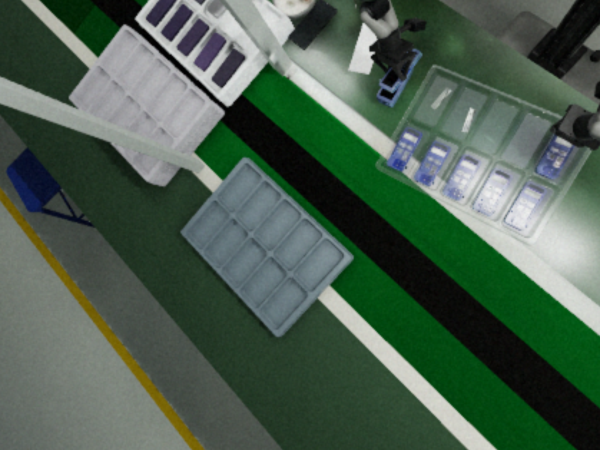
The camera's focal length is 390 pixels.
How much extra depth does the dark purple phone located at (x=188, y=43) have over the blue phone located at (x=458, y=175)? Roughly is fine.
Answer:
19 centimetres.
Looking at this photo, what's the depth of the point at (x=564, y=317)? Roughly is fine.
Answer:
103 centimetres.
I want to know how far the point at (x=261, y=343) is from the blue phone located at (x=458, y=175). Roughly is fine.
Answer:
79 centimetres.
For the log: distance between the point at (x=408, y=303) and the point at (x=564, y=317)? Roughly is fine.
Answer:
39 centimetres.
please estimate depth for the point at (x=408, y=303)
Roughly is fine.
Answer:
114 centimetres.
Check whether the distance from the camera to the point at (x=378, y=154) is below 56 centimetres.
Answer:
No.
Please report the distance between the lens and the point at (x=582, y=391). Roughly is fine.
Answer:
102 centimetres.
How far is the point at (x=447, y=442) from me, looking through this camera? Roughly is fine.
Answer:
109 centimetres.
